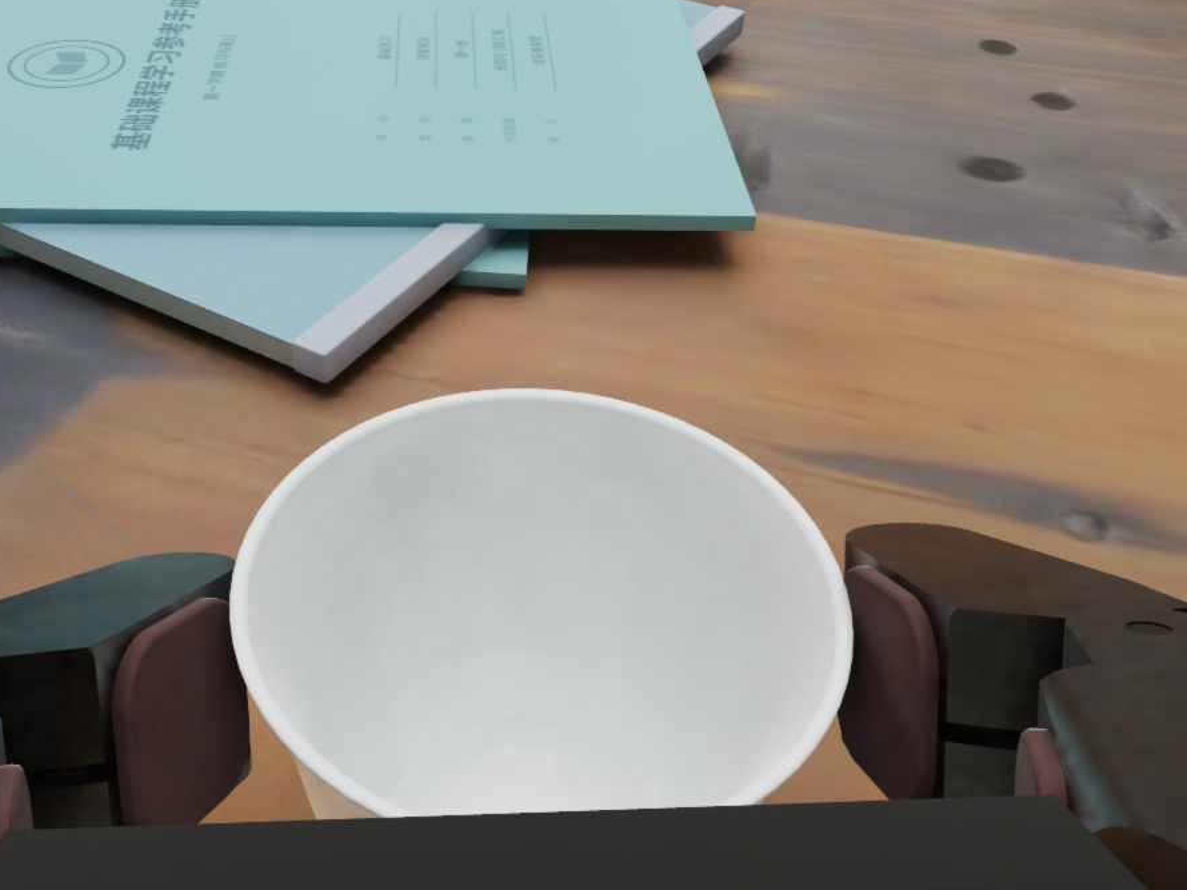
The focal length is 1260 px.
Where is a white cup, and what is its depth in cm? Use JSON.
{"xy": [610, 658], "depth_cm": 24.0}
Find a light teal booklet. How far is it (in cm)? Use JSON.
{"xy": [390, 128], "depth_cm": 43.4}
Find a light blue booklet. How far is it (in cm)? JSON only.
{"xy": [263, 300], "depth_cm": 36.3}
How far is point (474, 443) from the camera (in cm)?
21.9
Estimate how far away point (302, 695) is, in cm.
19.9
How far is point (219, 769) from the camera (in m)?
0.181
